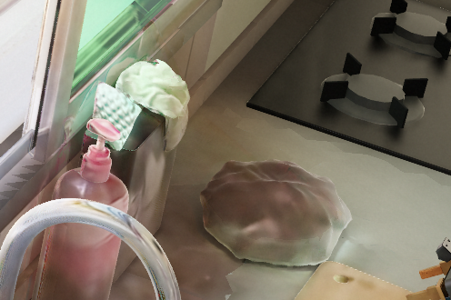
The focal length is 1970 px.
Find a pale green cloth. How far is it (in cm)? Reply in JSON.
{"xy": [165, 87], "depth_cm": 290.4}
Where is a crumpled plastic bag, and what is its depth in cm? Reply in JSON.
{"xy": [254, 225], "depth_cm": 301.9}
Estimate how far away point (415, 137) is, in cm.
353.1
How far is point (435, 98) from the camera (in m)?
3.70
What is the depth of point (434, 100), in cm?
368.8
